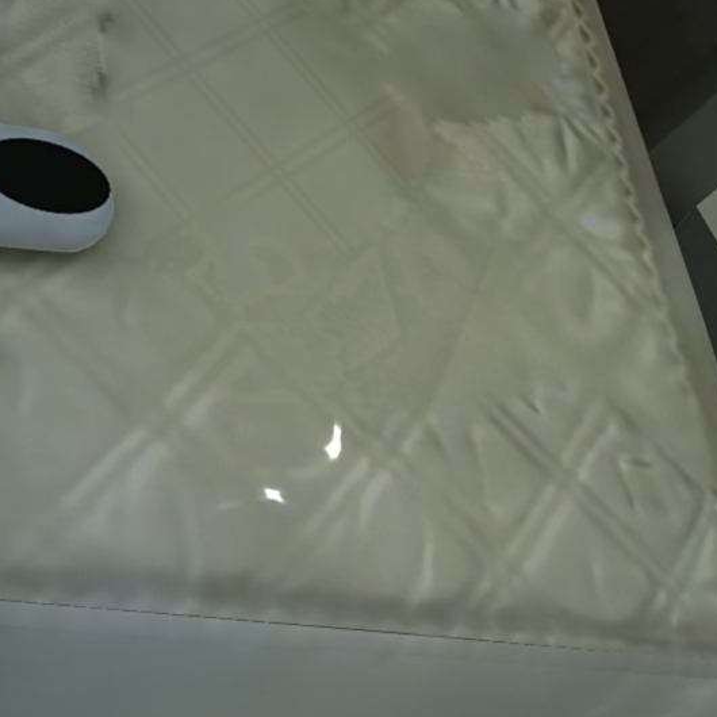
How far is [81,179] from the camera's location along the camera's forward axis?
44.3 centimetres

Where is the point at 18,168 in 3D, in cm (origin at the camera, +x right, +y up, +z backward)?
(-8.3, 4.6, -43.0)

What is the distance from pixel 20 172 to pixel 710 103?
1.940ft

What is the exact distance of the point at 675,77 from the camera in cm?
93.6

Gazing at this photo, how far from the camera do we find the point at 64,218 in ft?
1.42

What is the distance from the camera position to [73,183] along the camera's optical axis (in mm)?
440

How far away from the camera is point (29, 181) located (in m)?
0.43

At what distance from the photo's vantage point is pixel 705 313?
125.3 cm

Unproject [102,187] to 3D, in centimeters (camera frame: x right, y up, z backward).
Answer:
(-6.4, 4.3, -44.6)

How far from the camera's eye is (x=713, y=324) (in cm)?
125.2

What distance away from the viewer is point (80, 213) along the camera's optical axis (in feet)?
1.43

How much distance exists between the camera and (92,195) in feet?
1.45

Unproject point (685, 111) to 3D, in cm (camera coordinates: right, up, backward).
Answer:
(17.5, 13.2, -94.7)
